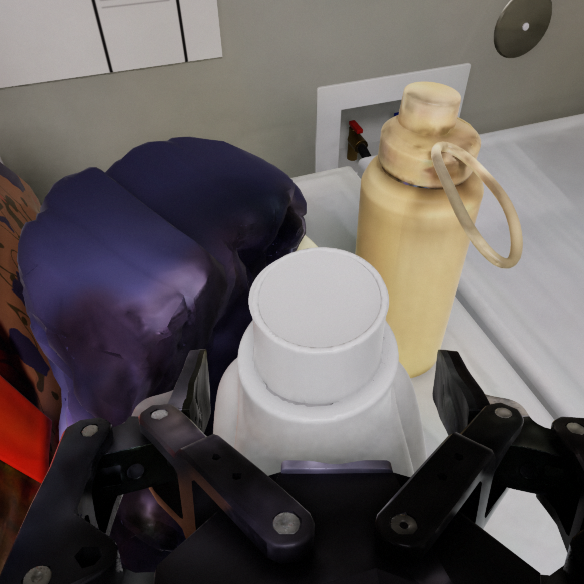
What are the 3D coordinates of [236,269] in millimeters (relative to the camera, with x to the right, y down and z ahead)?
(-41, -17, 401)

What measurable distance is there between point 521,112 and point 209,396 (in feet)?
3.313

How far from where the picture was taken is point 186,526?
14.5 cm

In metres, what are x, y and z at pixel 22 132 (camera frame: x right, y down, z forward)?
(-0.369, -0.217, 0.740)

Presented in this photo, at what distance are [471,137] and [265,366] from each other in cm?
26.4

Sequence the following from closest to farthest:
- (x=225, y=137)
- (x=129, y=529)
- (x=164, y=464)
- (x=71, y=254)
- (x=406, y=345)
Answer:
(x=164, y=464)
(x=129, y=529)
(x=71, y=254)
(x=406, y=345)
(x=225, y=137)

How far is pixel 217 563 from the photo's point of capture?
0.366 feet

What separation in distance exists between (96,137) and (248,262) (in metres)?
0.461

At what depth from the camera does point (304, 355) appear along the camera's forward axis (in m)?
0.155

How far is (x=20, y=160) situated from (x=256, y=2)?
0.395 metres

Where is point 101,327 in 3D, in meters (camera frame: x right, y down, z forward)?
(-0.109, 0.020, 0.306)

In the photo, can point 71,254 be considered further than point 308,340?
Yes

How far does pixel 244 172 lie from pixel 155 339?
22.4 centimetres

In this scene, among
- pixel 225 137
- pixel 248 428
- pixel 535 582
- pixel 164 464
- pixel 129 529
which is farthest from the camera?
pixel 225 137

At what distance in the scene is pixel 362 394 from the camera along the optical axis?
0.173m

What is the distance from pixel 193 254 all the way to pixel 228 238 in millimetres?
68

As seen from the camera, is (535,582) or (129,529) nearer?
(535,582)

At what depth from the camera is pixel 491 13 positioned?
0.851 meters

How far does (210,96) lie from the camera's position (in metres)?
0.792

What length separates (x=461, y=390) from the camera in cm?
17.0

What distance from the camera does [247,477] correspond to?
0.126 metres

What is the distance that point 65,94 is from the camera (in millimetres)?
725
